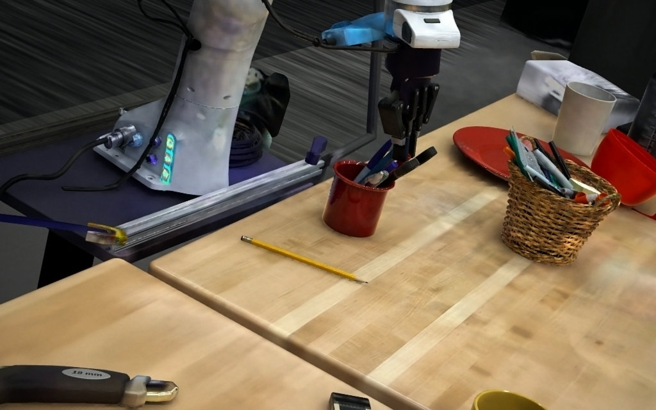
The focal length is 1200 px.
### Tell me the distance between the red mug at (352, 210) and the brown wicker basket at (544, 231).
about 30 cm

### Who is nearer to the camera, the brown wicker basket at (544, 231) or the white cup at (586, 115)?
the brown wicker basket

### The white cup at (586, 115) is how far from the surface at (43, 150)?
about 100 cm

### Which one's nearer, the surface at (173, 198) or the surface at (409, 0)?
the surface at (409, 0)

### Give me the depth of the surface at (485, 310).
about 158 cm

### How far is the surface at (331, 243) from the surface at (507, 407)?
about 50 cm

